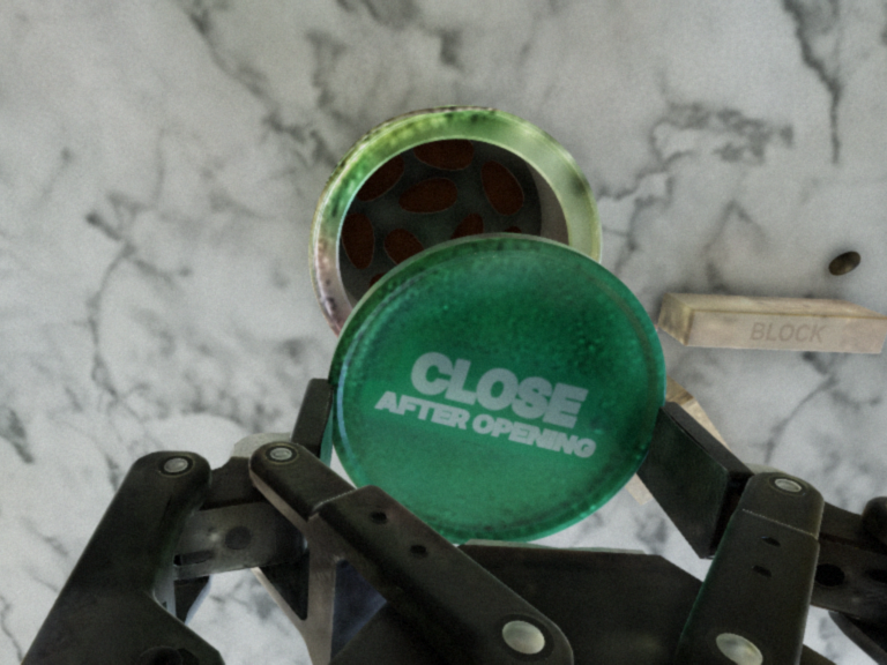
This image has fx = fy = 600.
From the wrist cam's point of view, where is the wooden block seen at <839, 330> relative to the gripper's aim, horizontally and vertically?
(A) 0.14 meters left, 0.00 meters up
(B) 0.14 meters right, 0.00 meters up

B

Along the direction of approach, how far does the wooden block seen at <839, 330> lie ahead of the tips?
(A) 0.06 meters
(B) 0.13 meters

A

